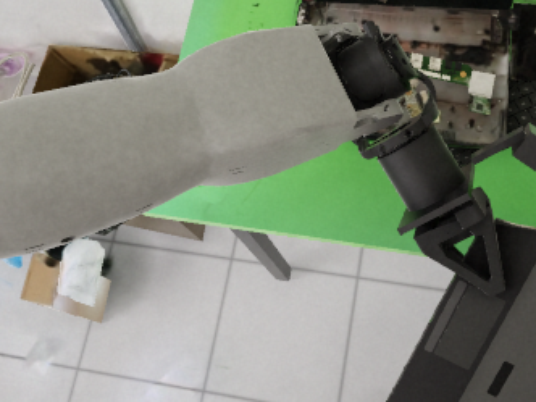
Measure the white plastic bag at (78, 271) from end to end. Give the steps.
True size ≈ 11.6 cm
Endpoints: (73, 300), (85, 240)
Size in the image = sqrt((85 - 73)^2 + (300 - 240)^2) = 61 px
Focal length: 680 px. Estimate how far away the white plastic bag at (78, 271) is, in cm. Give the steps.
Distance = focal length * true size / size in the image = 680 * 11.6 / 61 = 129.3 cm
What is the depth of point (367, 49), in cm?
54.9
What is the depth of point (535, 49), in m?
0.84
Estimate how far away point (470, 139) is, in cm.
80.1
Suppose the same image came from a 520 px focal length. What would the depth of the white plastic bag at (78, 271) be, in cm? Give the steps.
Distance = focal length * true size / size in the image = 520 * 11.6 / 61 = 98.9 cm
